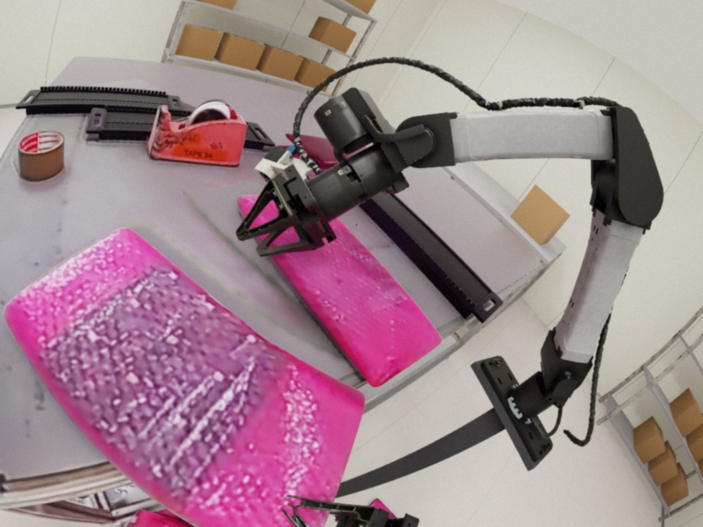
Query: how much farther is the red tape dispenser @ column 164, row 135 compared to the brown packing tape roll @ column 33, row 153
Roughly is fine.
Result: Just about 20 cm.
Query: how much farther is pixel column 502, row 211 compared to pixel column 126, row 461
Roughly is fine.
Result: Just about 159 cm.
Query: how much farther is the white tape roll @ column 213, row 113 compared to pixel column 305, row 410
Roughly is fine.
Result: Just about 25 cm.
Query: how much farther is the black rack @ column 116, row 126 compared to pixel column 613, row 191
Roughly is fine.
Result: Just about 23 cm.
